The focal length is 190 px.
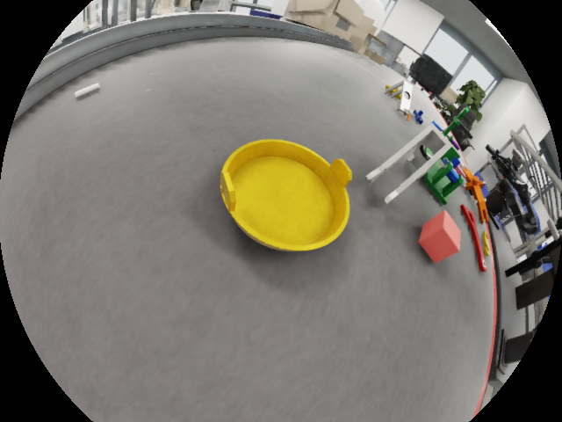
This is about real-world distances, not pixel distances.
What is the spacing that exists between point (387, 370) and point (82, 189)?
278mm

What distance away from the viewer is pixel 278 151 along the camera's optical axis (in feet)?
0.48

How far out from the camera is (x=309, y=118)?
23.1 centimetres

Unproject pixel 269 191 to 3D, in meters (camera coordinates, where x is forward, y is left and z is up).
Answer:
(0.130, 0.008, 0.013)

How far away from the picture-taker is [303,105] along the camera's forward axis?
0.807 ft

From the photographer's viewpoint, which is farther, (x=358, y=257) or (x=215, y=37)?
(x=215, y=37)

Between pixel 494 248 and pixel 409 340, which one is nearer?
pixel 409 340

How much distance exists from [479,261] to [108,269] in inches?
18.32

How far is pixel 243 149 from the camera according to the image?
0.13 meters

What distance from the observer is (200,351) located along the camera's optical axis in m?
0.08

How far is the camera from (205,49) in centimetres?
30.2

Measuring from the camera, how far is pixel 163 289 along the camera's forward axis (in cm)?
9.1

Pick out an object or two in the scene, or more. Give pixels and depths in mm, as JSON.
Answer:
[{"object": "pan", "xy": [284, 201], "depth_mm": 129}, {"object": "flat red toy", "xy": [481, 263], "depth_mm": 195}, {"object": "red block", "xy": [437, 243], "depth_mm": 151}, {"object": "beam", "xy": [471, 186], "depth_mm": 317}]

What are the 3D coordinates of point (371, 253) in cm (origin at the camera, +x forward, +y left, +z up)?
(14.9, -7.6, -3.6)

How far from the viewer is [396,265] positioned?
0.494 feet

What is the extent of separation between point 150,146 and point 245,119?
0.334ft

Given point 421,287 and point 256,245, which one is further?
point 421,287

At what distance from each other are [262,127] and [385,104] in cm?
42.7
